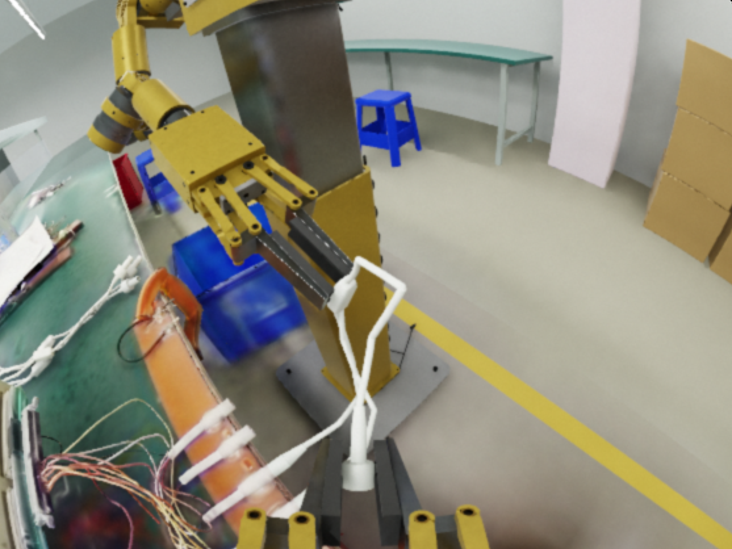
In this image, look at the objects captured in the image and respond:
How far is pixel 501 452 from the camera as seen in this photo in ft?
2.739

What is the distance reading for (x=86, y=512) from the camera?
17.6 cm

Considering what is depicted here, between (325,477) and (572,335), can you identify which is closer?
(325,477)

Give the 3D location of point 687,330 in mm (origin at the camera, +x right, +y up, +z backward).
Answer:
(1486, -240, -963)

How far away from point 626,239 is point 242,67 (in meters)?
1.926

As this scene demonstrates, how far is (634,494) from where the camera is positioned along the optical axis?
616 millimetres

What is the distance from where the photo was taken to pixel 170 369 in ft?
0.974

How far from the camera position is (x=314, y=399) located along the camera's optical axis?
1.002m

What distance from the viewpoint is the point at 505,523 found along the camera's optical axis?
67.7cm

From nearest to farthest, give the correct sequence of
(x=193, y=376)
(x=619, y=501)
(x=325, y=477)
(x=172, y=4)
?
(x=325, y=477)
(x=193, y=376)
(x=172, y=4)
(x=619, y=501)

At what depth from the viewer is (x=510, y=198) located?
1741mm

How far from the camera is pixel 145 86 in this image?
0.277m

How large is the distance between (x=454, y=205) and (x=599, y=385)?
3.884 ft

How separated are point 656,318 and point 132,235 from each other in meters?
1.861

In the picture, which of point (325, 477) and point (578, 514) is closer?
point (325, 477)

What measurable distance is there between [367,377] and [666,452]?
129.1cm

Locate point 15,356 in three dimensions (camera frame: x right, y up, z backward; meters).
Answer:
(-0.636, -0.146, -0.328)

